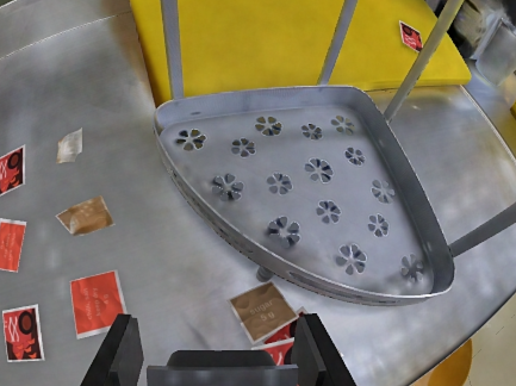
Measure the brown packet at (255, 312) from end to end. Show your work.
Actual size ≈ 4.4 cm
Endpoints: (239, 323), (283, 296)
Size in the image = sqrt((283 - 239)^2 + (323 - 296)^2) = 52 px
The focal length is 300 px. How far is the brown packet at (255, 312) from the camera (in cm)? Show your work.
Depth = focal length * actual size / size in the image = 300 * 4.4 / 52 = 25.4 cm
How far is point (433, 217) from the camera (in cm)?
22.5
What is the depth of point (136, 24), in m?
0.315
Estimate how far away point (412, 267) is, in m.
0.235
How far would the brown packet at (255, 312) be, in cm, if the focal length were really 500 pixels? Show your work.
Depth = focal length * actual size / size in the image = 500 * 4.4 / 52 = 42.3 cm
